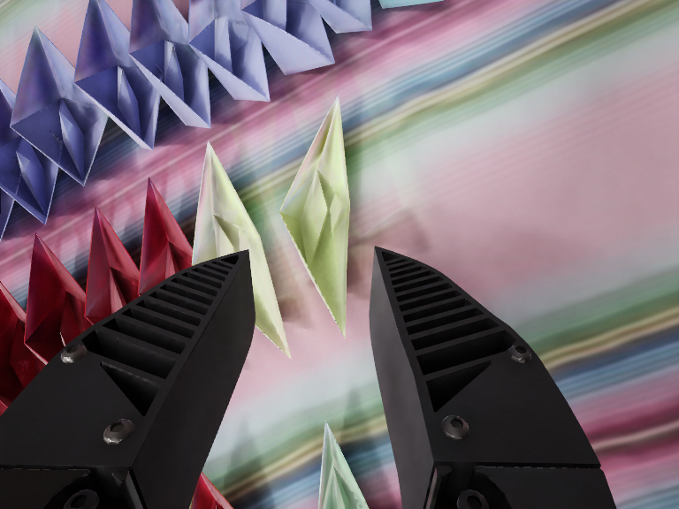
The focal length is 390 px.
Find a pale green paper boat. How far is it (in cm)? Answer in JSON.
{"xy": [308, 201], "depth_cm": 16.2}
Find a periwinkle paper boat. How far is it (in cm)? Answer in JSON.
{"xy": [72, 122], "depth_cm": 18.4}
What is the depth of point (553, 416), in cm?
5.7
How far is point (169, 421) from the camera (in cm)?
6.2
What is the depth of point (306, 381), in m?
0.16
